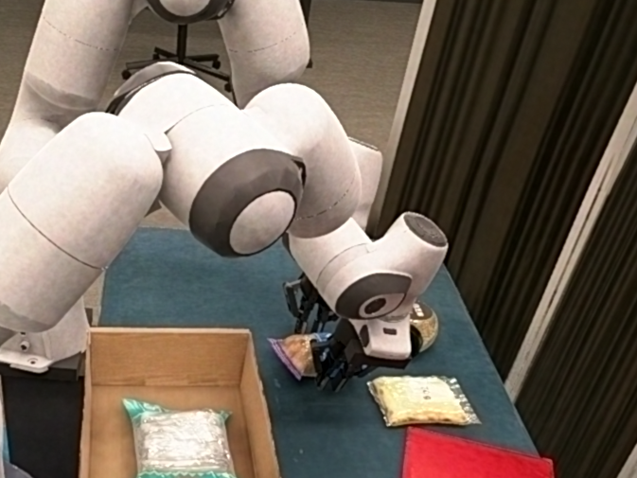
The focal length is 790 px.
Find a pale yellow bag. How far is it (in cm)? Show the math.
Location: (398, 395)
Opposite edges: (375, 401), (466, 399)
Apparent size = √((466 - 375)² + (401 - 399)²) = 91 px
Physical size ≈ 15.5 cm
Distance = focal length × physical size / apparent size = 790 × 15.5 / 91 = 134.6 cm
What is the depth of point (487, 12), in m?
1.64
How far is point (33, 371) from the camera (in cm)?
126.9
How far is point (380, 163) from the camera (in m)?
1.25
